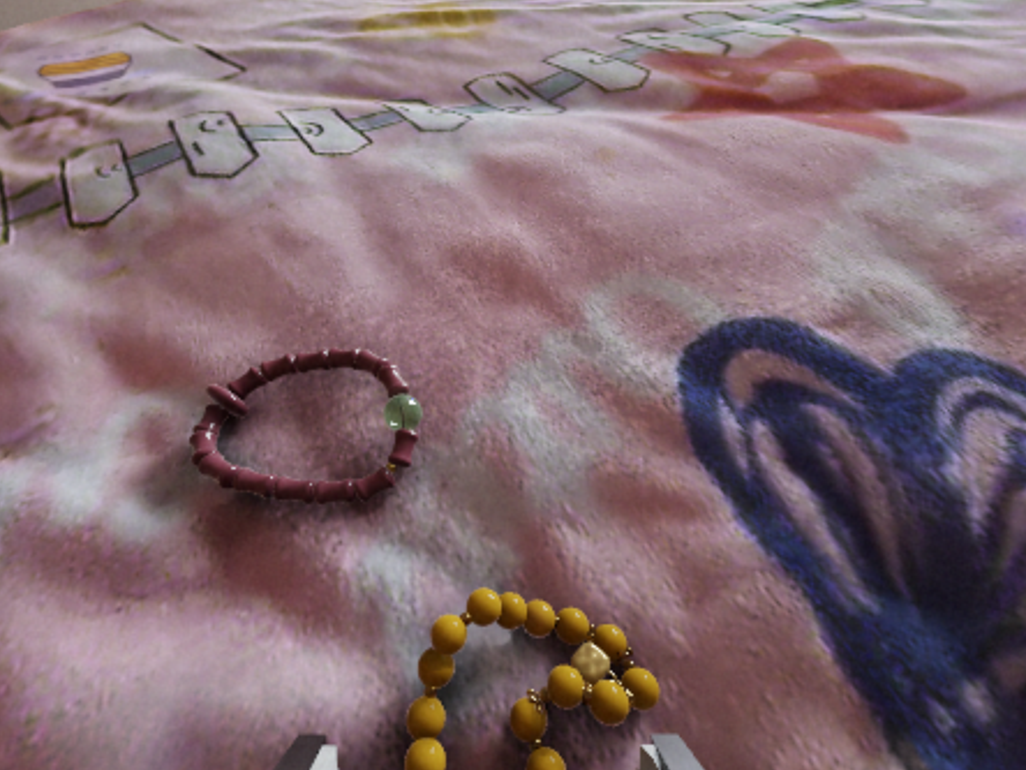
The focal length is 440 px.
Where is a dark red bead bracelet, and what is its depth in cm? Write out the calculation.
Position in the image: (400, 408)
Edge pixels: (201, 416), (415, 433)
Span in the image = √((415 - 201)² + (433 - 416)²) = 215 px
Actual span ≈ 6.9 cm
Distance = focal length × actual span / span in the image = 440 × 6.9 / 215 = 14.1 cm
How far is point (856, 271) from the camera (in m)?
0.161
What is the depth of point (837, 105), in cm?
24.9
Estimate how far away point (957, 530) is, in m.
0.112
